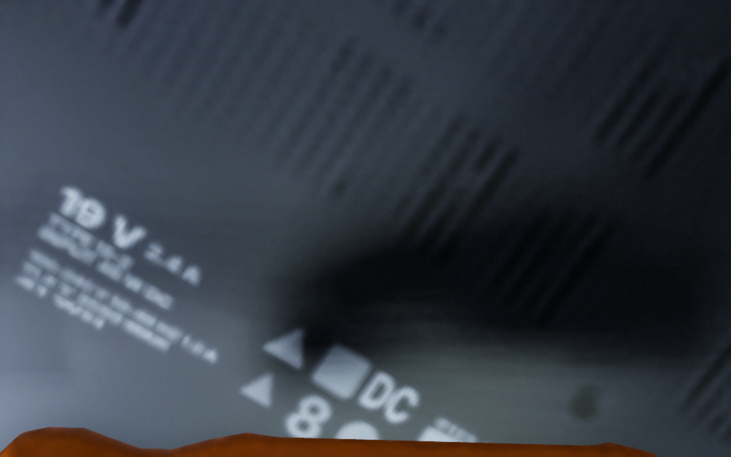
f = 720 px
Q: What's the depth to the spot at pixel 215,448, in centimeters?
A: 8.4cm
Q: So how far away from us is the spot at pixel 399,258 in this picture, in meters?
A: 0.119m
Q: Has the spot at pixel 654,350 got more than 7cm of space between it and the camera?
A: Yes
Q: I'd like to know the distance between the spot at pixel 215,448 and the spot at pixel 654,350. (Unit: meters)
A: 0.079m
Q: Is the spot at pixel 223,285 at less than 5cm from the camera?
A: No
